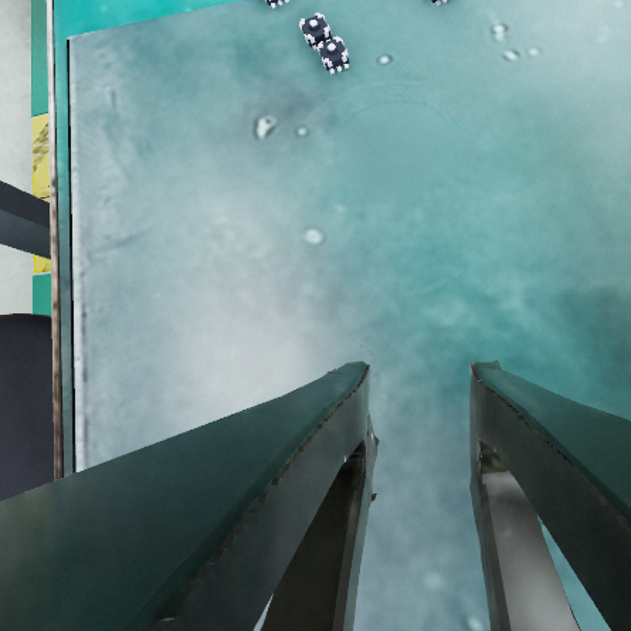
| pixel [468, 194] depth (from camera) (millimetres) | 130 |
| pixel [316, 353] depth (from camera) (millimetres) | 135 |
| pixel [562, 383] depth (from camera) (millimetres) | 119 |
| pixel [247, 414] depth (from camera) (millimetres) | 51 |
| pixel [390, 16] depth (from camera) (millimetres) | 141 |
